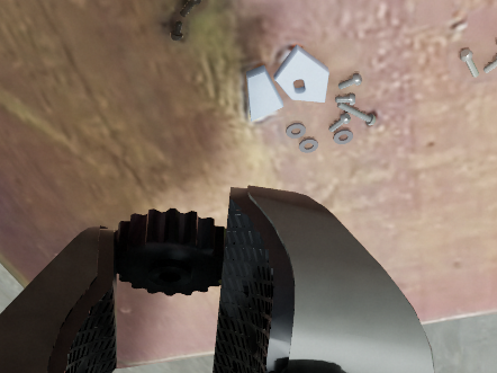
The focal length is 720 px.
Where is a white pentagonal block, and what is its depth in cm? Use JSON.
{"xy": [319, 72], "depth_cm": 27.4}
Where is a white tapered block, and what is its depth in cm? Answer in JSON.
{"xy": [261, 98], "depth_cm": 28.5}
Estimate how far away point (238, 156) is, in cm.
31.9
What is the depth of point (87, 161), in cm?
32.0
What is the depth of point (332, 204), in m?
0.350
